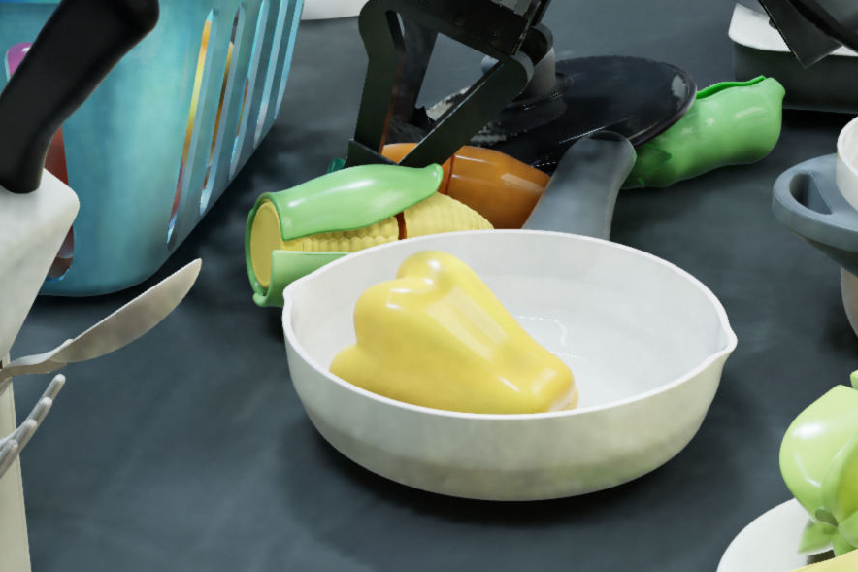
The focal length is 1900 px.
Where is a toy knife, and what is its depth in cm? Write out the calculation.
Position in the image: (88, 24)
Edge pixels: (30, 48), (92, 93)
Size in pixels = √((92 - 30)² + (93 - 48)²) = 77 px
Physical size ≈ 1.4 cm
Depth = focal length · physical size / size in pixels = 1900 · 1.4 / 77 = 34.5 cm
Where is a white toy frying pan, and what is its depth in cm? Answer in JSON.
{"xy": [573, 290], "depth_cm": 54.9}
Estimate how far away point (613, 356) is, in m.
0.536
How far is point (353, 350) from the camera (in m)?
0.471
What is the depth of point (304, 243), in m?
0.542
